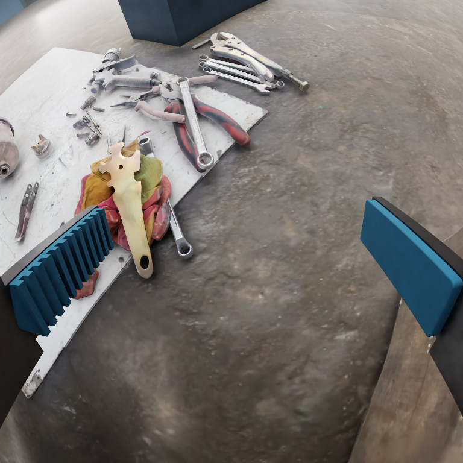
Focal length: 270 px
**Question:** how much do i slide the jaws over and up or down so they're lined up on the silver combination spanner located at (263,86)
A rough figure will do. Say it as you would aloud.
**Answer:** right three centimetres and up eight centimetres

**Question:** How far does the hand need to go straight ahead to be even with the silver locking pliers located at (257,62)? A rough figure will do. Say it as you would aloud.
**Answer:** thirty-eight centimetres

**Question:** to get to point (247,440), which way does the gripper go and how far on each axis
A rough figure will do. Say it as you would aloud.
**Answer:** right one centimetre, down twenty-four centimetres and forward one centimetre

